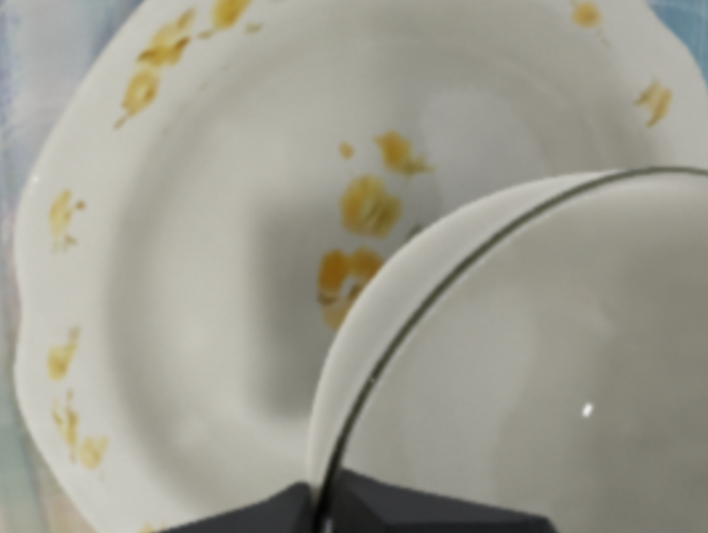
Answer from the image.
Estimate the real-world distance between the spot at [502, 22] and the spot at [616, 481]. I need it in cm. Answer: ~13.0 cm
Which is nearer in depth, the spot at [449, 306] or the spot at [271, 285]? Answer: the spot at [449, 306]
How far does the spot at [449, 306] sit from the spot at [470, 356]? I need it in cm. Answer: ~1.7 cm
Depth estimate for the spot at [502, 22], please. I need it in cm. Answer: ~21.3 cm
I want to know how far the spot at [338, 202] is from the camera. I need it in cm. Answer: ~23.0 cm
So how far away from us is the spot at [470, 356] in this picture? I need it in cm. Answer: ~20.6 cm
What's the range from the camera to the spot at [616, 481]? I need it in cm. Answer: ~21.0 cm
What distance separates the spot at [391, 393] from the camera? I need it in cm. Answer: ~19.8 cm
